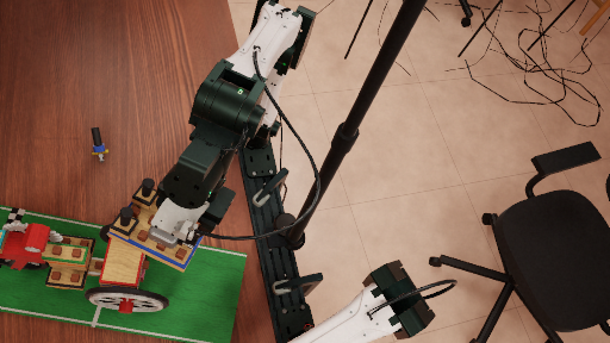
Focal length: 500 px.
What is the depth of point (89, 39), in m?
1.24
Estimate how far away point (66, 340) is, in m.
0.94
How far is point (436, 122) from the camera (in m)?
2.56
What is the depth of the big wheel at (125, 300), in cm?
88.0
